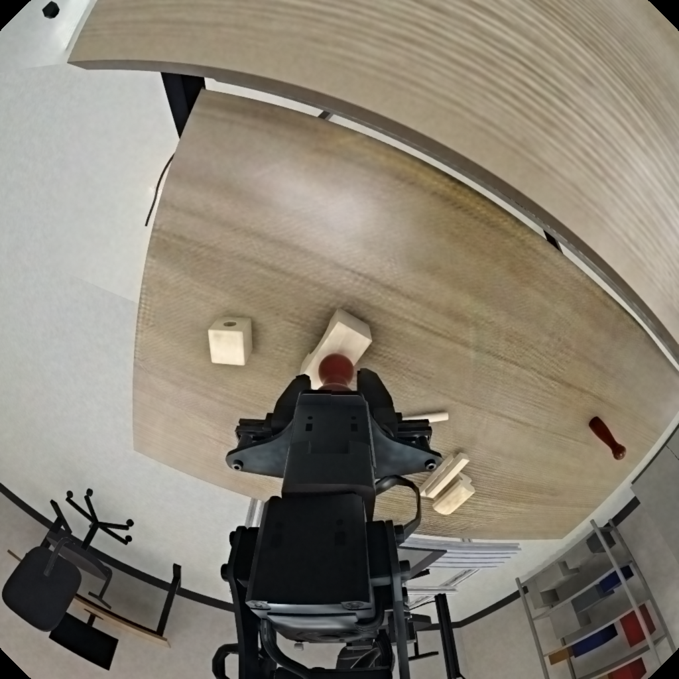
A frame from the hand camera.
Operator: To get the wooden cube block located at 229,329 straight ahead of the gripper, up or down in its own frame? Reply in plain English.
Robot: To aim directly at the wooden cube block located at 229,329, the end effector must shift, in its own frame, up.
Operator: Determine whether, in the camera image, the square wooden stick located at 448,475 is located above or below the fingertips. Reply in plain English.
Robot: In the camera image, the square wooden stick located at 448,475 is below the fingertips.
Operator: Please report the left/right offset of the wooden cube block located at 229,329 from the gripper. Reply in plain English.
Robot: 8.0 centimeters left to line up with the wooden cube block located at 229,329.
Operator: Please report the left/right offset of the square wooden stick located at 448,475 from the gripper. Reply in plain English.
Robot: 12.2 centimeters right to line up with the square wooden stick located at 448,475.
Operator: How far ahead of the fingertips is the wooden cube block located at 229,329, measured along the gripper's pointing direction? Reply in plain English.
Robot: 4.7 centimeters.
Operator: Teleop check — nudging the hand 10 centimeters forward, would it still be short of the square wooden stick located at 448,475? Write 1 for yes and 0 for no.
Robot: 0
